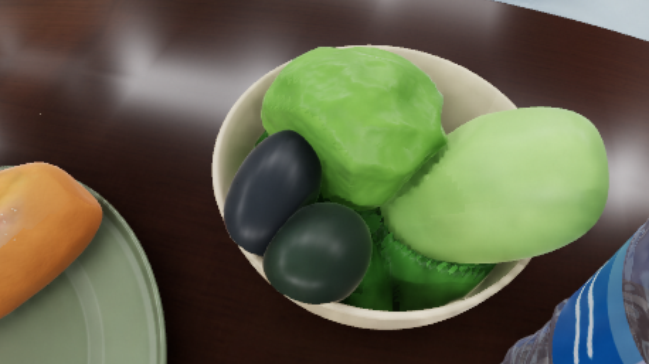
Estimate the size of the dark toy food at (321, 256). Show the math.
Physical size ~ 3.8 cm
Edge pixels: (286, 221), (354, 288)
Size in pixels = sqrt((354 - 286)**2 + (288 - 221)**2) = 95 px
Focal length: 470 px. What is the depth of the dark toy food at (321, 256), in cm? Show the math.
Depth = focal length * physical size / size in pixels = 470 * 3.8 / 95 = 18.8 cm
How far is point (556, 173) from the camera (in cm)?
15.8
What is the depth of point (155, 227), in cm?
27.5
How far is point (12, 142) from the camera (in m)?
0.323
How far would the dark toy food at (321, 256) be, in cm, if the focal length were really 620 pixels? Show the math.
Depth = focal length * physical size / size in pixels = 620 * 3.8 / 95 = 24.8 cm
